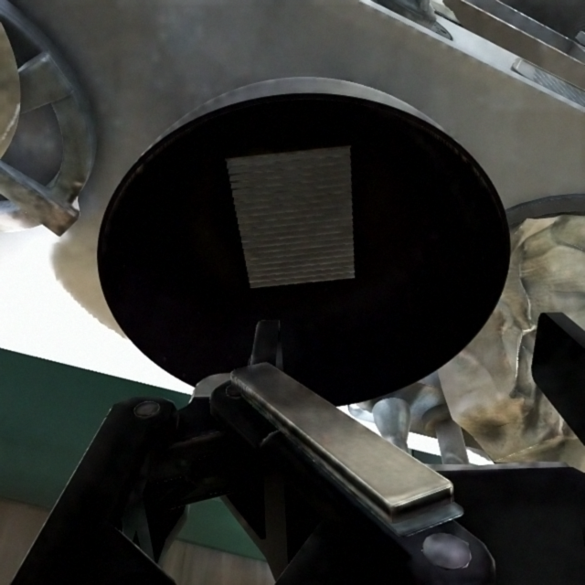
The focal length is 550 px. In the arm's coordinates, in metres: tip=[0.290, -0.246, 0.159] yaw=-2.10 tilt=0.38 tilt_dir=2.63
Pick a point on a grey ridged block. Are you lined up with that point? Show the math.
Grey ridged block: pixel (271, 191)
Going straight down, the gripper lands at: (362, 146)
Error right in the image ≈ -0.043 m
Error up in the image ≈ -0.017 m
Image right, in the arm's axes = (cos(yaw), sin(yaw)) = (cos(-2.10), sin(-2.10)) = (-0.505, -0.863)
Image up, in the arm's axes = (-sin(yaw), cos(yaw)) = (0.863, -0.505)
Move = error right * image right + error up * image up = -0.043 * (-0.505, -0.863) + (-0.017) * (0.863, -0.505) = (0.007, 0.046) m
New position = tip + move = (0.290, -0.246) + (0.007, 0.046) = (0.297, -0.200) m
Distance to move = sqrt(0.007^2 + 0.046^2) = 0.047 m
Lined up (within 0.02 m)? 0.047 >= 0.02, so no
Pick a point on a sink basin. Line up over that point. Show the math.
Sink basin: pixel (514, 214)
Going straight down, the gripper lands at: (362, 146)
Error right in the image ≈ 0.093 m
Error up in the image ≈ -0.060 m
Image right, in the arm's axes = (cos(yaw), sin(yaw)) = (cos(-2.10), sin(-2.10)) = (-0.505, -0.863)
Image up, in the arm's axes = (-sin(yaw), cos(yaw)) = (0.863, -0.505)
Move = error right * image right + error up * image up = 0.093 * (-0.505, -0.863) + (-0.060) * (0.863, -0.505) = (-0.099, -0.050) m
New position = tip + move = (0.290, -0.246) + (-0.099, -0.050) = (0.191, -0.296) m
Distance to move = sqrt((-0.099)^2 + (-0.050)^2) = 0.111 m
Lined up to begin with (within 0.02 m)? 0.111 >= 0.02, so no
